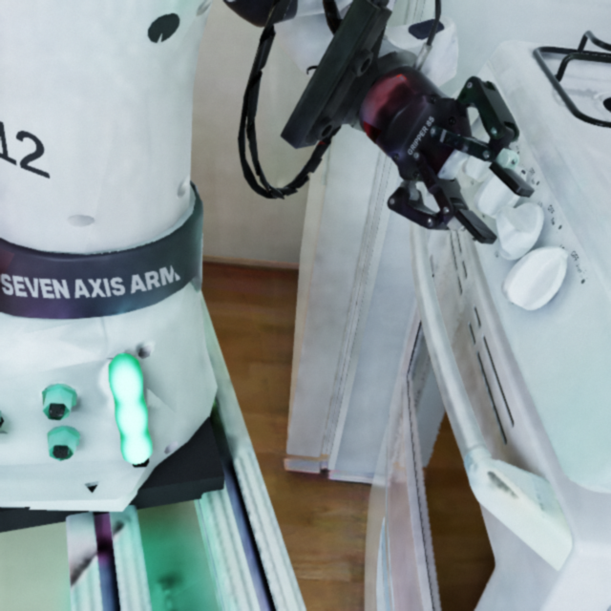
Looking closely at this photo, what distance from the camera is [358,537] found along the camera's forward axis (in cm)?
137.8

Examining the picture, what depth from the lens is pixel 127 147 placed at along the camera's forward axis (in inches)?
12.54

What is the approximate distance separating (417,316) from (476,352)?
0.347 m

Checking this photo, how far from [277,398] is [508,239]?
1134 millimetres

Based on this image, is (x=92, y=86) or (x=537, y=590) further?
(x=537, y=590)

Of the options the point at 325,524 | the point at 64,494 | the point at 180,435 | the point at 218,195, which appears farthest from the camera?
the point at 218,195

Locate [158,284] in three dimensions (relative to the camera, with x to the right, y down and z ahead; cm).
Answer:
(-7.4, -1.0, 36.4)

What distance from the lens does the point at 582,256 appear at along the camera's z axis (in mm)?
525

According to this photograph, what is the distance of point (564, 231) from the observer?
1.838 feet

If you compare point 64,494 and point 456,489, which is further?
point 456,489

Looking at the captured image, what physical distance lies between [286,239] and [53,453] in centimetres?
169.8

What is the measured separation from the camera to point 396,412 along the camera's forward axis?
3.543 ft

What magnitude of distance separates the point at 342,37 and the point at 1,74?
1.167 feet

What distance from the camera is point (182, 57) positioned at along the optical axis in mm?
312

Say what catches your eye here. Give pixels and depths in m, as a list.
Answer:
- fridge door (316,334): 1.276 m
- stove grate (558,77): 0.750 m

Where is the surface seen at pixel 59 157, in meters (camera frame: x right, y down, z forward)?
(-0.105, -0.064, 0.310)

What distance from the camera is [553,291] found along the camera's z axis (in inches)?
20.66

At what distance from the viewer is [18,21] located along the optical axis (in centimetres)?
26.8
